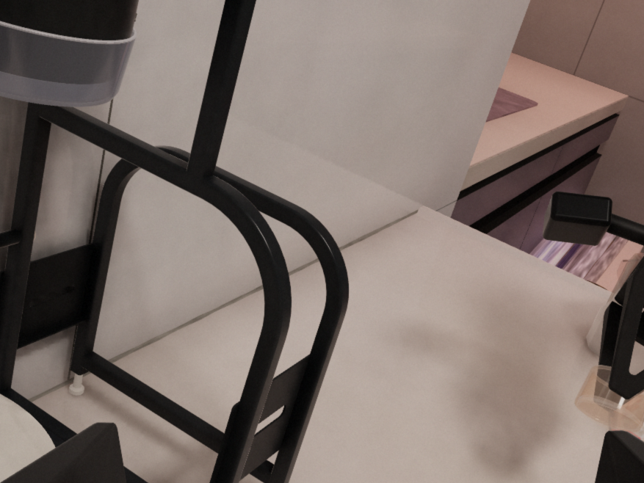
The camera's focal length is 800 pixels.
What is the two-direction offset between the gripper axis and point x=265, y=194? Aligning the claw with point x=265, y=194 in the gripper's frame takes 51 mm to the left and 94 mm down.
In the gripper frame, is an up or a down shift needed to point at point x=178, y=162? In the gripper frame, pointing straight at point x=178, y=162 requires the gripper to move down.
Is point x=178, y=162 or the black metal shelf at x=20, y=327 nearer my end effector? Point x=178, y=162 sits closer.
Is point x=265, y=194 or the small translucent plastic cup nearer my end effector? Point x=265, y=194 sits closer.
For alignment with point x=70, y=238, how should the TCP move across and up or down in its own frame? Aligning the claw with point x=70, y=238 in the end effector's frame takes 182 mm to the left and 143 mm down.
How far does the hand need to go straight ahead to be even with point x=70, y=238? Roughly 368 mm ahead of the tips.
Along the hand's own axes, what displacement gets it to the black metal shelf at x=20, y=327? It's 207 mm to the left, 184 mm down and 326 mm forward in the gripper's frame.
